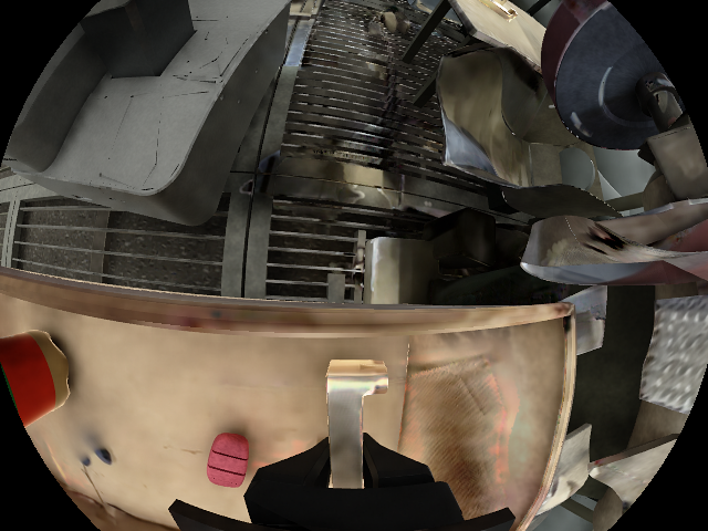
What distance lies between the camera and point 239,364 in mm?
145

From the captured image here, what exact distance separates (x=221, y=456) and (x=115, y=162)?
1.168 feet

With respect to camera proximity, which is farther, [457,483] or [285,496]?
[457,483]

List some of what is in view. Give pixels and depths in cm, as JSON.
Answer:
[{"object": "beige flat bar", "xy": [346, 376], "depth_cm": 11.6}, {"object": "pinkish-red rounded block", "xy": [231, 460], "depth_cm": 11.9}]

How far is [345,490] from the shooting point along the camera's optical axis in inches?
2.38

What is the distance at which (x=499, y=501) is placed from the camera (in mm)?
82

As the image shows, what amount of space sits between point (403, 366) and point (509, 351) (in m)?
0.089

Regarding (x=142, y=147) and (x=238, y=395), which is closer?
(x=238, y=395)

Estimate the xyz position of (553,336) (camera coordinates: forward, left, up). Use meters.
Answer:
(0.082, -0.086, -0.031)

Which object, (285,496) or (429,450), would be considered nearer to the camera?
(285,496)

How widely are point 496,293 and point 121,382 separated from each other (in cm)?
47.5

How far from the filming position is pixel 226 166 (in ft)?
1.294

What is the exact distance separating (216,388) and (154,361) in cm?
4.9

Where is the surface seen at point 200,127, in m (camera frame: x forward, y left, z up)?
(0.244, 0.193, 0.173)

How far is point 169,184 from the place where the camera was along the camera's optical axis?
0.233 m

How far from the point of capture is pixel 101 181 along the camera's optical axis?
199 millimetres

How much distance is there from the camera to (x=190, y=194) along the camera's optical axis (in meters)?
0.293

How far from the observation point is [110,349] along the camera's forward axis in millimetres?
115
